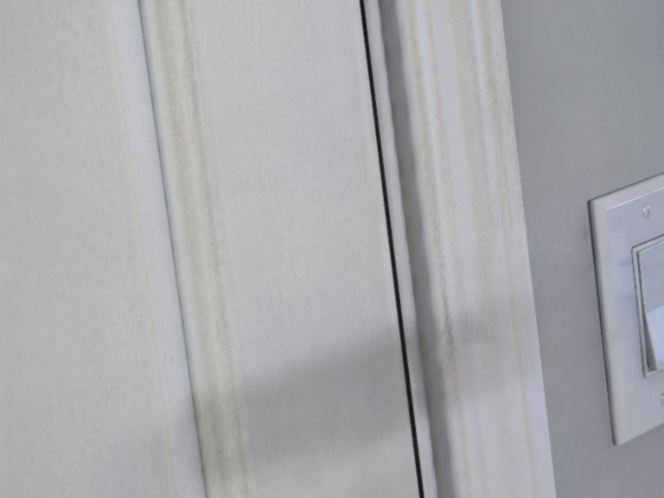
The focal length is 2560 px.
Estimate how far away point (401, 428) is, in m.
1.153
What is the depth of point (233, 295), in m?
1.066
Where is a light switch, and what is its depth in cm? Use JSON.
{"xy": [627, 228], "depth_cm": 125.5}
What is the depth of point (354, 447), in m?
1.128
